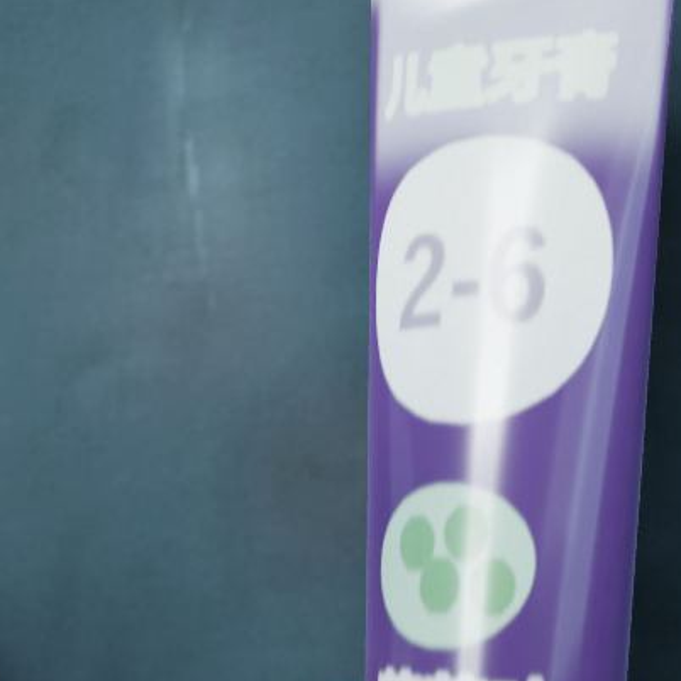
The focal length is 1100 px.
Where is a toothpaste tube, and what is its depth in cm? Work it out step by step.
Pixel: (549, 490)
Edge pixels: (369, 389), (645, 408)
Apparent size = √((645 - 369)² + (408 - 389)²) = 277 px
Actual size ≈ 3.8 cm
Distance from the camera = focal length · actual size / apparent size = 1100 · 3.8 / 277 = 15.1 cm
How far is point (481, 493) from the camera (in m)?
0.139
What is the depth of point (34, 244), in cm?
22.1
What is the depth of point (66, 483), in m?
0.211
